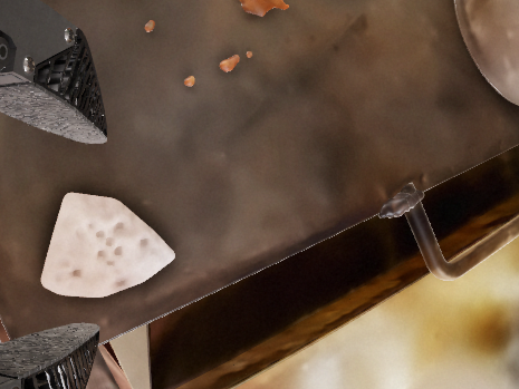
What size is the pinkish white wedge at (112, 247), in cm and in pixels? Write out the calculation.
True size ≈ 4.4 cm
Opposite edges: (100, 297), (123, 204)
Size in the image = sqrt((123 - 100)^2 + (297 - 204)^2) = 96 px
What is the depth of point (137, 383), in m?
0.904
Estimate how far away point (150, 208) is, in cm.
23.4
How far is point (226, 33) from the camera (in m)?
0.251
